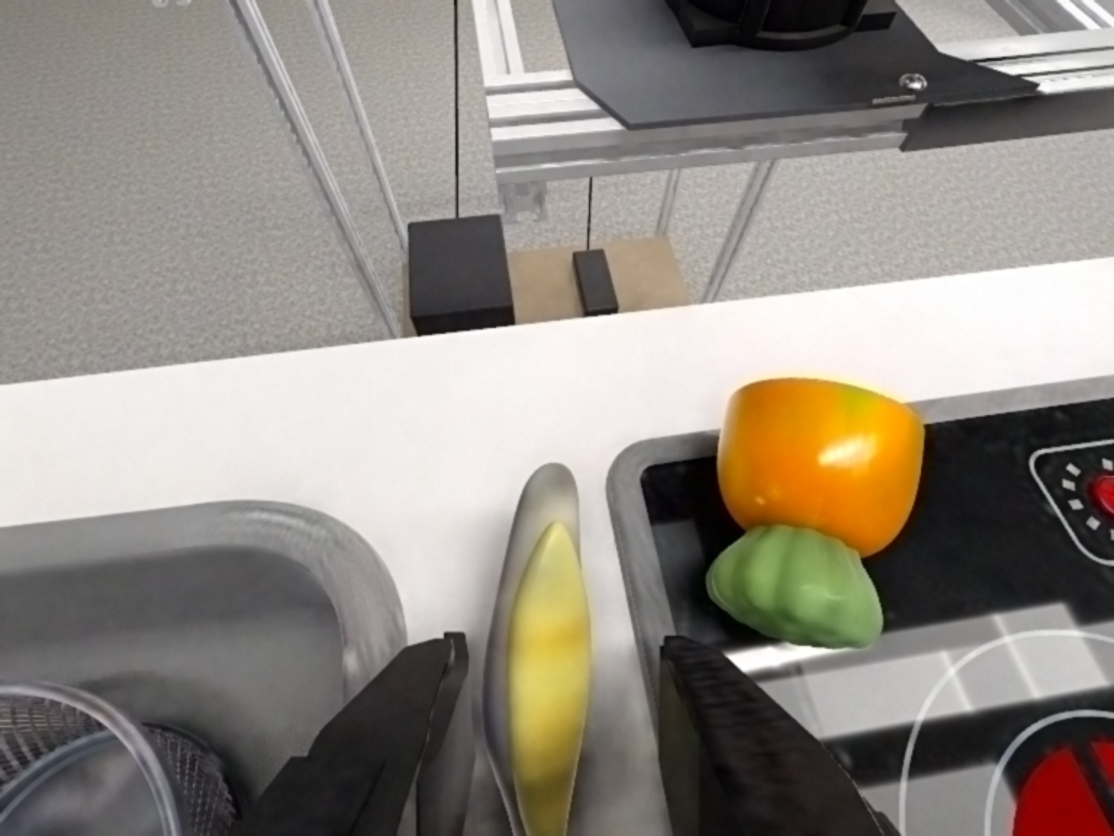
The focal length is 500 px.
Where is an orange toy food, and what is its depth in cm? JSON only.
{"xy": [833, 500], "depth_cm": 8.8}
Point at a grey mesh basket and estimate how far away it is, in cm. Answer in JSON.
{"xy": [155, 771], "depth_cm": 10.9}
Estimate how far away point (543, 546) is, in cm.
9.2
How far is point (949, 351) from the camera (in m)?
0.147
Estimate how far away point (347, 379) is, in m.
0.141
